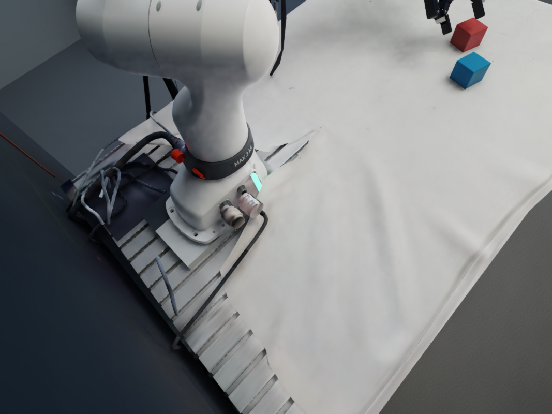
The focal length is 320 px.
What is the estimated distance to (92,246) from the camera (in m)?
0.700

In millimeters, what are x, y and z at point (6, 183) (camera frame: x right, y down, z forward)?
(-458, -39, 537)

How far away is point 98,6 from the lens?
1.175ft

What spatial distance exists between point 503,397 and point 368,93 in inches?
43.16

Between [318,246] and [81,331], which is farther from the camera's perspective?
[318,246]

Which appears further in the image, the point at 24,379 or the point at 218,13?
the point at 218,13

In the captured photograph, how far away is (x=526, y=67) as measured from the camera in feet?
2.573

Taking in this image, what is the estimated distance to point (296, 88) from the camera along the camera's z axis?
834mm

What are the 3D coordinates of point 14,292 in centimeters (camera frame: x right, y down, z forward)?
(-24.8, 8.1, 29.9)

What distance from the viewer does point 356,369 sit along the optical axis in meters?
0.521

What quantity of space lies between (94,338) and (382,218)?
1.660 ft

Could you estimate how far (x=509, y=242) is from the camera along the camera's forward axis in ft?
4.411

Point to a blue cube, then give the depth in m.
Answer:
(472, 68), 0.734 m

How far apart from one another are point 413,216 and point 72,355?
580 millimetres

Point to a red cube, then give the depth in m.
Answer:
(463, 36), 0.805 m

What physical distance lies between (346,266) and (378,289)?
0.219 ft

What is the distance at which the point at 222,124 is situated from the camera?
18.49 inches

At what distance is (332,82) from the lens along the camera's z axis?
0.830 metres

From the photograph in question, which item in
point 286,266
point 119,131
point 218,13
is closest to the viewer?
point 218,13
